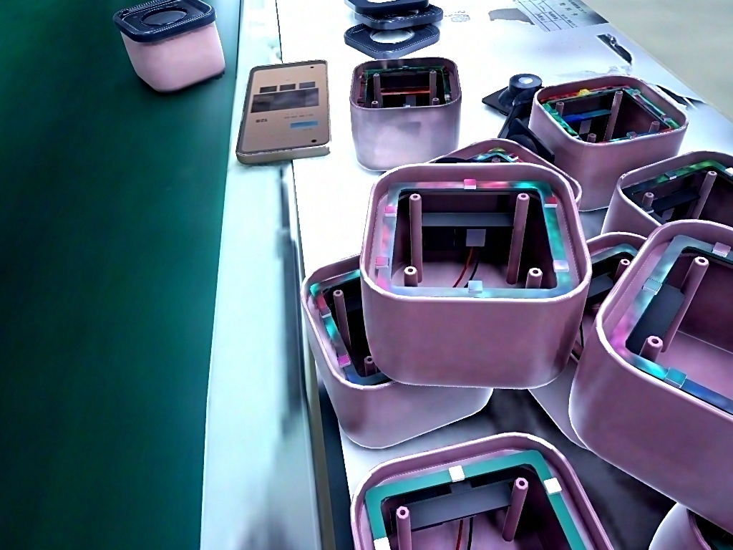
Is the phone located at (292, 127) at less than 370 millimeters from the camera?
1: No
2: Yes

1

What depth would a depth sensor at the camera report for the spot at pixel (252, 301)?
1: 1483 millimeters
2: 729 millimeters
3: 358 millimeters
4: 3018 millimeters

3

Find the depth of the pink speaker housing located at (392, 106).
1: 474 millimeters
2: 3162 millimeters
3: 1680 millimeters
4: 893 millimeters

1

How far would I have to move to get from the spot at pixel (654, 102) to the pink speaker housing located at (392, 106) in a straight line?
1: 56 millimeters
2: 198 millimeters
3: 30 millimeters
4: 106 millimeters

2

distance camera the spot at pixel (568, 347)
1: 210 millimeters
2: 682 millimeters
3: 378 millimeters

1

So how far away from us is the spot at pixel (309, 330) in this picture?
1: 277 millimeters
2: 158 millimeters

1

